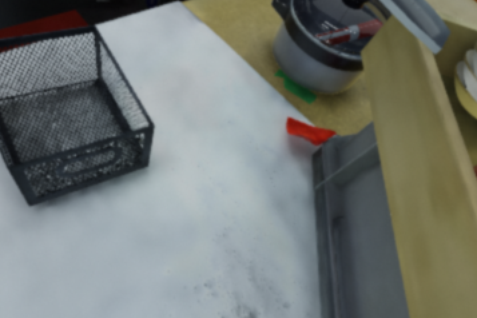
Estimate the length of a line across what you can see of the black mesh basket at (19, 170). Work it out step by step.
Actual size ≈ 12.6 cm
Edge pixels: (32, 34), (97, 184)
Apparent size = √((97 - 32)² + (184 - 34)²) = 163 px
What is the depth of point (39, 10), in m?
1.32
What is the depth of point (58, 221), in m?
0.24
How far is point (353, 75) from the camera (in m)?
0.35
